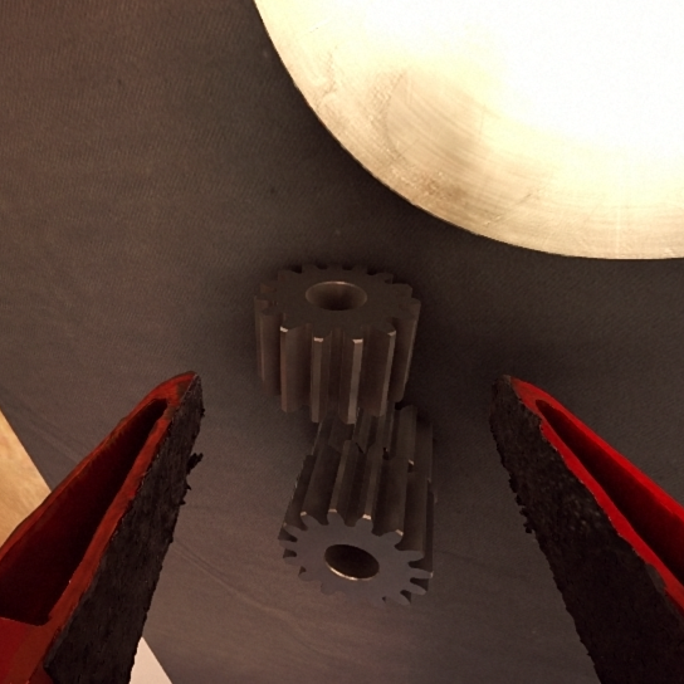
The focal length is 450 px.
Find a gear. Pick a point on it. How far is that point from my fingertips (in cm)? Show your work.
Where the fingertips would meet: pixel (341, 412), depth ≈ 10.0 cm
Gear: pixel (350, 532), depth ≈ 11.6 cm
Ahead = object depth - fingertip depth = 11.6 - 10.0 = 1.6 cm
Right of the fingertips ≈ 0.4 cm
Down from the fingertips ≈ 3.5 cm
Straight-line distance = sqrt(ahead^2 + right^2 + down^2) = sqrt(1.6^2 + 0.4^2 + 3.5^2) = 3.9 cm
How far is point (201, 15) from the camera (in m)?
0.111
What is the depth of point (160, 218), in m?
0.145
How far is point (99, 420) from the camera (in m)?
0.210
